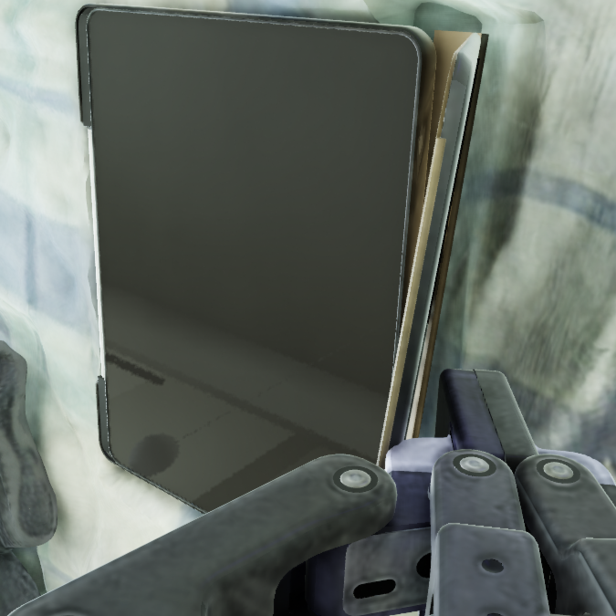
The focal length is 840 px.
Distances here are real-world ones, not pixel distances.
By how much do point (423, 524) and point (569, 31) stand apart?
0.23 meters

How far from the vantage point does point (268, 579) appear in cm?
10.5

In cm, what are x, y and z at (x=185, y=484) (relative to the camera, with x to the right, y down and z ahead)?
(-7.5, 10.7, 51.3)

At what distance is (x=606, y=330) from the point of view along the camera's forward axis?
0.956 feet

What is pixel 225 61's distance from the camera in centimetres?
40.6

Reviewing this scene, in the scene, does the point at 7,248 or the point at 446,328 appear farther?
the point at 7,248

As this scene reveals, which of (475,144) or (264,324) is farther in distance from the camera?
(264,324)

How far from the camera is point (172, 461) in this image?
0.52 metres

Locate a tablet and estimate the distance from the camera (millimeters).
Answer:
[237,366], 456 millimeters

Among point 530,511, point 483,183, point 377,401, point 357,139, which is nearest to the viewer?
point 530,511

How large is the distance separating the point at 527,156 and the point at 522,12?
51 millimetres

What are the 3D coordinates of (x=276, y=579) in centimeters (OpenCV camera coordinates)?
(-0.4, 3.4, 10.6)

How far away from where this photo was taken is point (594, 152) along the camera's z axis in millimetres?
296

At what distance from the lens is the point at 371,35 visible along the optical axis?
35.2cm

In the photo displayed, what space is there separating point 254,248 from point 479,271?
0.418 ft

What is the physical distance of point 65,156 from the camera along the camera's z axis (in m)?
0.51

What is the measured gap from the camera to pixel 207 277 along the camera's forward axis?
45.3 cm

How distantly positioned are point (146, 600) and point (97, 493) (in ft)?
1.71
